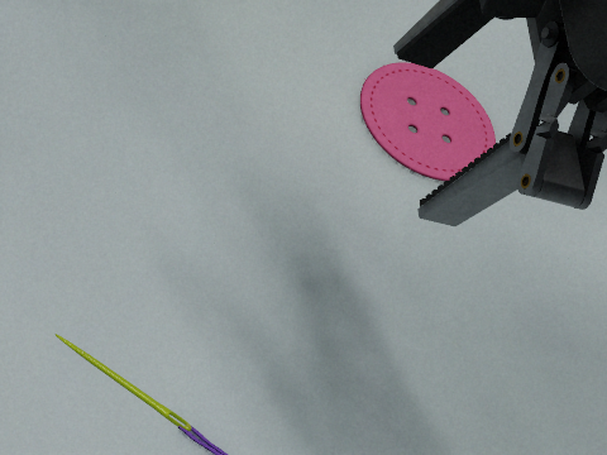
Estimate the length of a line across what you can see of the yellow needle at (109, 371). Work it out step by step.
Physical size ≈ 7.0 cm
Endpoints: (61, 336), (190, 430)
Size in the image = √((190 - 61)² + (430 - 336)²) = 160 px
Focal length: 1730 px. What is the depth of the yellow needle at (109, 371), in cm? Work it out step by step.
Distance from the camera = focal length · physical size / size in the image = 1730 · 7.0 / 160 = 75.7 cm
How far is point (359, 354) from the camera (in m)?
0.83
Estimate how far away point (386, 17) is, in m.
0.98
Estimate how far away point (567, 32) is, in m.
0.67
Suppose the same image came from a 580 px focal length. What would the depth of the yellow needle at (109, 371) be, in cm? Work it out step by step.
Distance from the camera = focal length · physical size / size in the image = 580 · 7.0 / 160 = 25.4 cm
